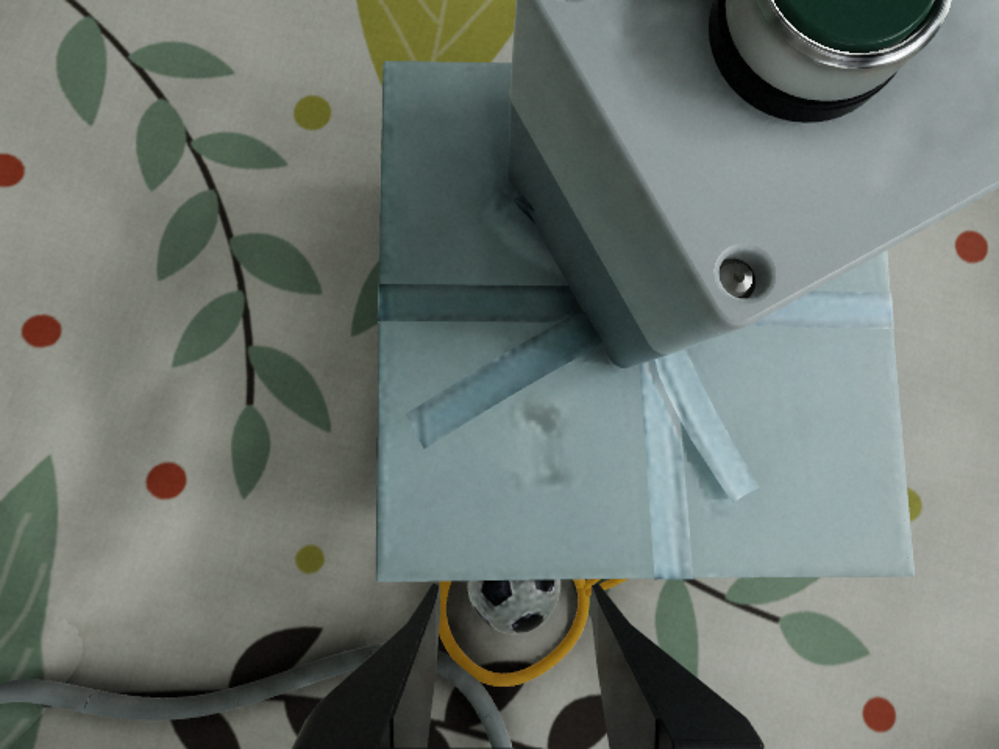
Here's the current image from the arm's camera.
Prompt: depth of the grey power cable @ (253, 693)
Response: 20.8 centimeters

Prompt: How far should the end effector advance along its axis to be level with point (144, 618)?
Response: 1.2 centimeters

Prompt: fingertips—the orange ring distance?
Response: 3.6 centimeters

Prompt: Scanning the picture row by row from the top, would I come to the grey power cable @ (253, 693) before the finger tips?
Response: No

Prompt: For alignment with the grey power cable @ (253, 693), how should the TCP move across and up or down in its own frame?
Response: Left 9.9 centimeters and down 4.0 centimeters

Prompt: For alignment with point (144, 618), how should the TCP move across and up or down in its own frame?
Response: Left 14.2 centimeters and down 1.3 centimeters

